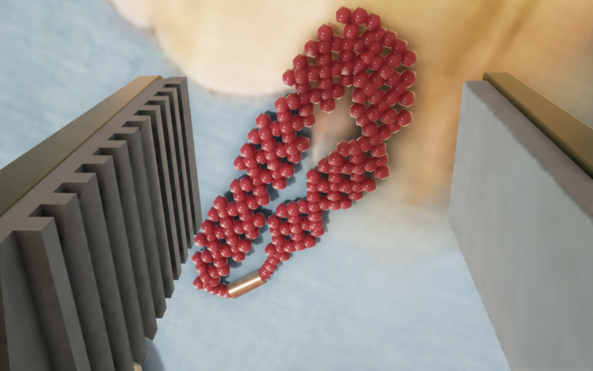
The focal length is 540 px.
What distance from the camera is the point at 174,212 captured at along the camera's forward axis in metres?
0.073

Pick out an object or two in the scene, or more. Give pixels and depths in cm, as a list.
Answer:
- dark red beaded bracelet (350, 66): 10.9 cm

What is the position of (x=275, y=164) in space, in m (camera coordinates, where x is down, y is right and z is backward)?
(-0.005, -0.004, -0.117)

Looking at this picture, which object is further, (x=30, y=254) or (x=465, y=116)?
(x=465, y=116)

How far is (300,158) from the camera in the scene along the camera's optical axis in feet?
0.386

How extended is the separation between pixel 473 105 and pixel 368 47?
0.138ft

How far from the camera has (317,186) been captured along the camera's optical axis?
0.119 m

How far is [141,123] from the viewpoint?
5.9cm

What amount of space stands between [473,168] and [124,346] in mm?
47

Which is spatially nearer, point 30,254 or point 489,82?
point 30,254

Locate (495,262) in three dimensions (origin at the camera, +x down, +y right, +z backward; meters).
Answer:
(0.009, 0.023, -0.061)

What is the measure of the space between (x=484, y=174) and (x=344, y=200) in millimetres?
57

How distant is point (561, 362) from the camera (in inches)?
1.73

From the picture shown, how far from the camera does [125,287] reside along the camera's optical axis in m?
0.054

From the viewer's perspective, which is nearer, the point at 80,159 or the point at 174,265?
the point at 80,159

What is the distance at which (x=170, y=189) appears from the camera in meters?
0.069

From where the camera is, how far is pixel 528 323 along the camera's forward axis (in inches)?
2.01

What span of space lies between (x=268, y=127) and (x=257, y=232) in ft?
0.084
